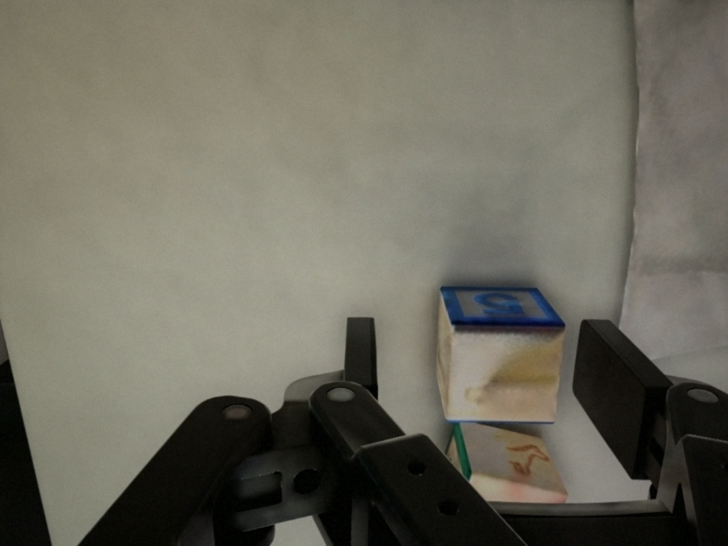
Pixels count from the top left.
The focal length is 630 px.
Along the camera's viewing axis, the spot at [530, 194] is 6.9 in out.
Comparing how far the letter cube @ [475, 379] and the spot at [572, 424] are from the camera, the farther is the spot at [572, 424].
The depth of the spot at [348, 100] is 6.6 in.
